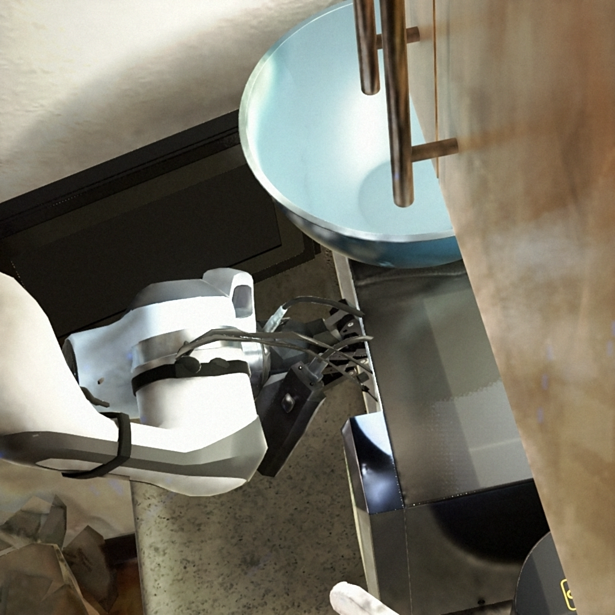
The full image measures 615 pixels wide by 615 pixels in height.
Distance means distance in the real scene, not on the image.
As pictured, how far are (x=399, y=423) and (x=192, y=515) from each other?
0.368 meters

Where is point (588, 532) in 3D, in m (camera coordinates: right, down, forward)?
(0.122, 0.098, 0.529)

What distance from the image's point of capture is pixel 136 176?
1.209 metres

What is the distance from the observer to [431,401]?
102.1 cm

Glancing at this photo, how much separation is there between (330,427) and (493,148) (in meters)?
0.807

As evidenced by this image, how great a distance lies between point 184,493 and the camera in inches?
39.70

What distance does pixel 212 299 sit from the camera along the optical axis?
1.019 m

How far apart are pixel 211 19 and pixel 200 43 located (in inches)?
1.29

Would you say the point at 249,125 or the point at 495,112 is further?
the point at 249,125

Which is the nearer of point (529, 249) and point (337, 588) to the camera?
point (529, 249)

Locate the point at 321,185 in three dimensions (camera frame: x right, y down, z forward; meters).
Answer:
(0.013, -0.114, 1.139)

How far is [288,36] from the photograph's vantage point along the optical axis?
1102 millimetres

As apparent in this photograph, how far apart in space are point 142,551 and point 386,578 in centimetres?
31.3

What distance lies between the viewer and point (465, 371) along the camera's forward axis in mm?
1034

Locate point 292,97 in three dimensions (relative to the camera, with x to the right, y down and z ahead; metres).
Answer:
(-0.014, -0.196, 1.132)

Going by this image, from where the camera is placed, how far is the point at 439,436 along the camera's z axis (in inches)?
39.44

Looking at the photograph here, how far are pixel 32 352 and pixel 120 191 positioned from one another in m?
0.400

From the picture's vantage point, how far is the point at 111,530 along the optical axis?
2.109m

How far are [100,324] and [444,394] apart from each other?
0.487 meters

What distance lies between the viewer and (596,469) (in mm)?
490

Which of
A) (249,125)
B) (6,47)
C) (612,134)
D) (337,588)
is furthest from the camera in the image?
(6,47)

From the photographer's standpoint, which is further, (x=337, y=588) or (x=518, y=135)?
(x=337, y=588)

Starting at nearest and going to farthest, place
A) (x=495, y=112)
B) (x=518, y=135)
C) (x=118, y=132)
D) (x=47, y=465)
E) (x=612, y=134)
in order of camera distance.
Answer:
(x=612, y=134)
(x=518, y=135)
(x=495, y=112)
(x=47, y=465)
(x=118, y=132)
